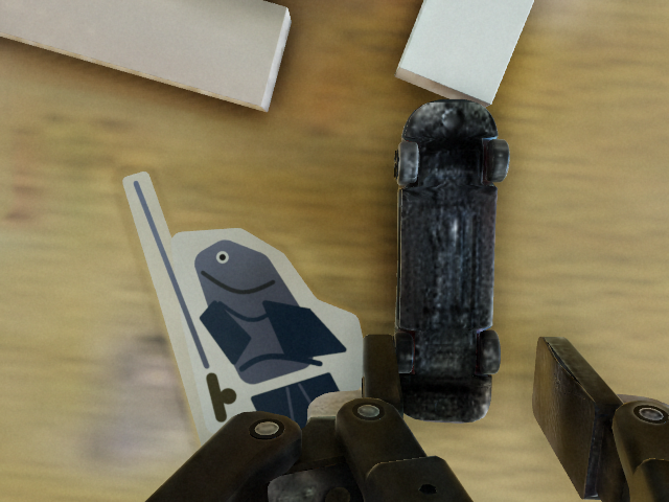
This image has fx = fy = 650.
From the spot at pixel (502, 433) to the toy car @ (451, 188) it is 74 millimeters.
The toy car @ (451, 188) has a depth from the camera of 155 millimeters.
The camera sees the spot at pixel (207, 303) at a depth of 179 millimeters.
